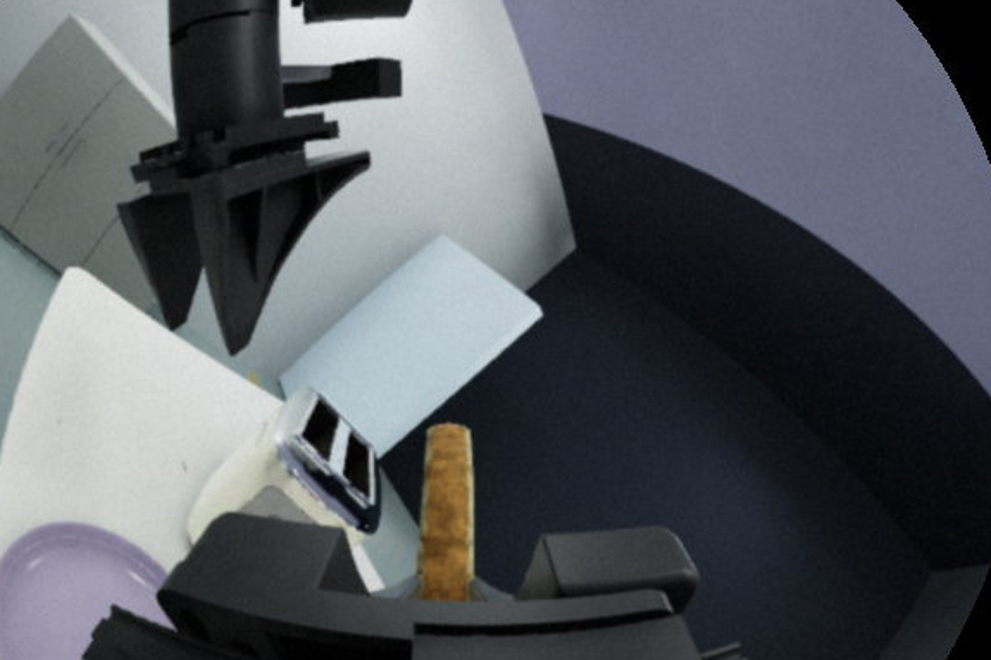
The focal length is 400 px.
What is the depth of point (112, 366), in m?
0.398
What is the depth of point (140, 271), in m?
1.365
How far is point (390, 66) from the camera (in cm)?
18.8
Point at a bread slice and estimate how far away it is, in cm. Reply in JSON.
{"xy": [448, 579], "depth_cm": 12.4}
